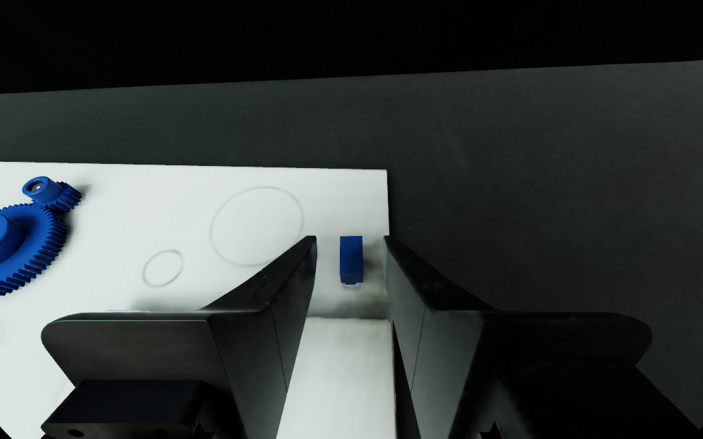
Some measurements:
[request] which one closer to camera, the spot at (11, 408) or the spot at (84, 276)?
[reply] spot at (11, 408)
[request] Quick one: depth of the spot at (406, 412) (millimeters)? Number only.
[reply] 132
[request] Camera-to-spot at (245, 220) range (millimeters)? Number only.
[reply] 183
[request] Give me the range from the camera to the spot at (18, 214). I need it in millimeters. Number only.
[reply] 175
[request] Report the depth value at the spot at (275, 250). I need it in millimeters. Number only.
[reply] 171
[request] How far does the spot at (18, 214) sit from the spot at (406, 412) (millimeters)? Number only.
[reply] 267
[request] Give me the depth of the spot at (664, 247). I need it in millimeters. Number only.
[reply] 176
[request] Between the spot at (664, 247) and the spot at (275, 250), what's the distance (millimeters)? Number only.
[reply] 254
